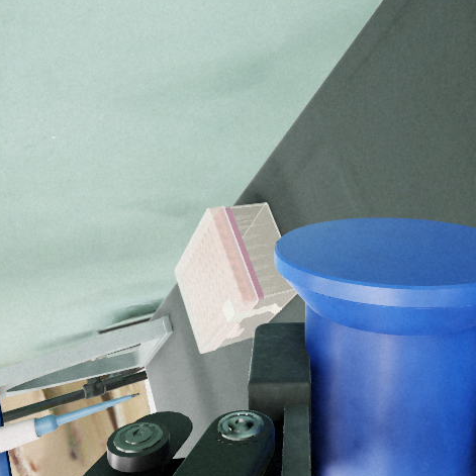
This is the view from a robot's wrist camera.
For alignment with the pink pipette tip box near (215,290), is a left correction of the hand required? Reply YES or NO.

YES.

how far is the pink pipette tip box near (215,290) in front of gripper along the direction its pointing
(in cm)

The axial distance from the jaws to the pink pipette tip box near (215,290) is 32.9 cm.

